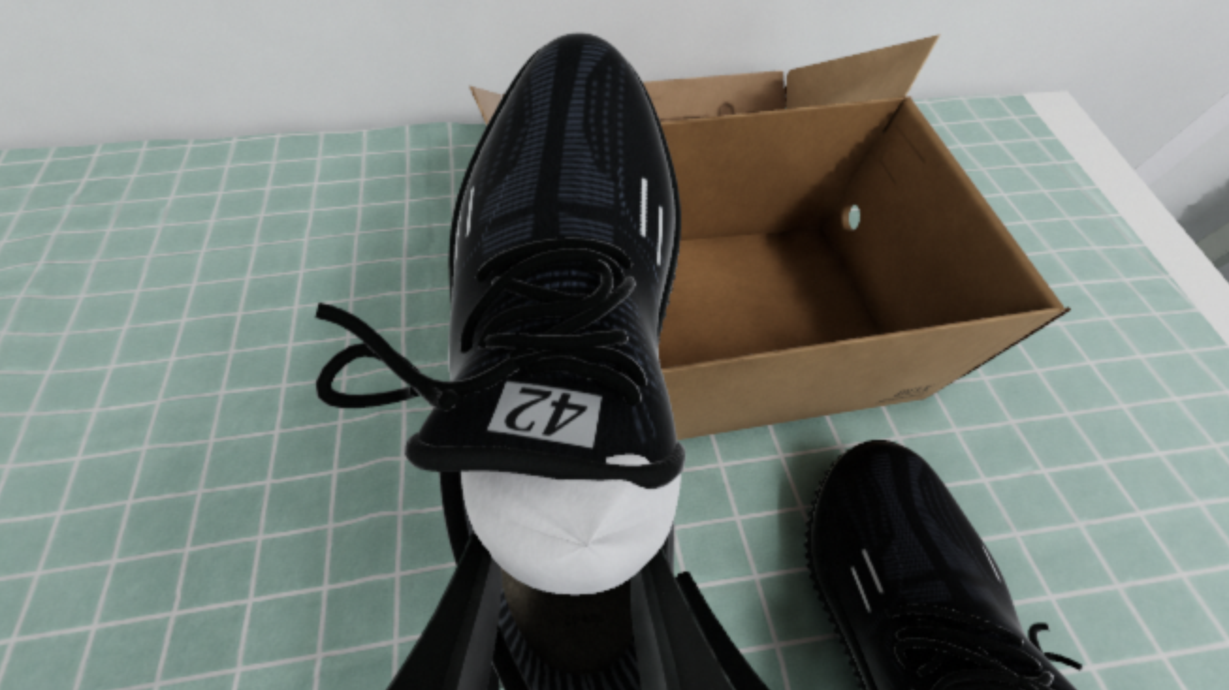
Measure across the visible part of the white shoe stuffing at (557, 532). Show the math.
Real span: about 4.1 cm
Opposite edges: (476, 532), (667, 534)
Span in pixels = sqrt((667 - 476)^2 + (534 - 532)^2) = 191 px
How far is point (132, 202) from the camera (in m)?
0.498
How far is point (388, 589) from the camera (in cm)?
31.7
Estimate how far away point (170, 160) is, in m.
0.531
